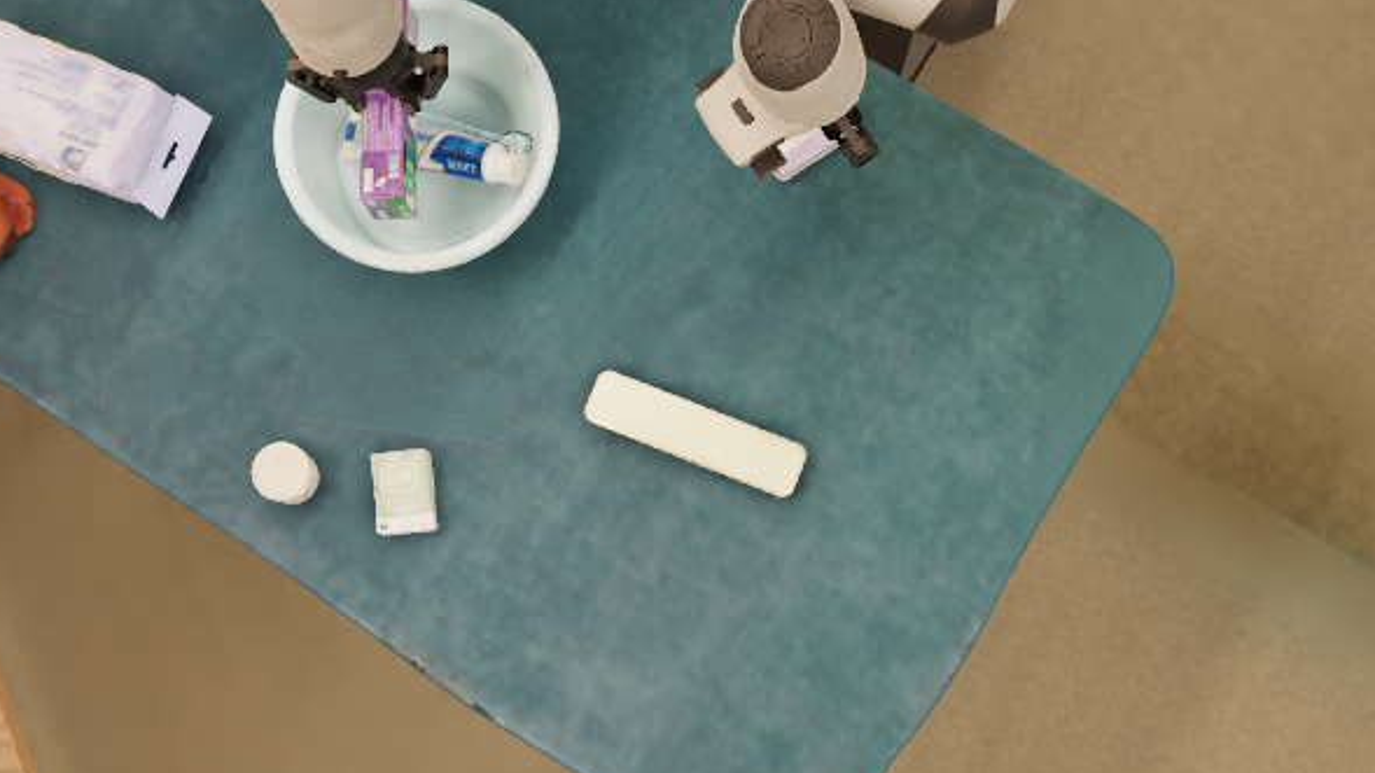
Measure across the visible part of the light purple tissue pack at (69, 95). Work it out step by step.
True size ≈ 11.6 cm
Edges: (39, 170), (87, 54)
Apparent size = √((87 - 39)² + (170 - 54)²) = 126 px
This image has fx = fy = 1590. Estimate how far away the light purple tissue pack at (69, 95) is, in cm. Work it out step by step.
Depth = focal length × true size / apparent size = 1590 × 11.6 / 126 = 146.4 cm
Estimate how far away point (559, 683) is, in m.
1.429
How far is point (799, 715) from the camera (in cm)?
140.5
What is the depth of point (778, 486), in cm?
141.3
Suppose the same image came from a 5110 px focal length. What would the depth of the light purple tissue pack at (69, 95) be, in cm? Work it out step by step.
Depth = focal length × true size / apparent size = 5110 × 11.6 / 126 = 470.4 cm
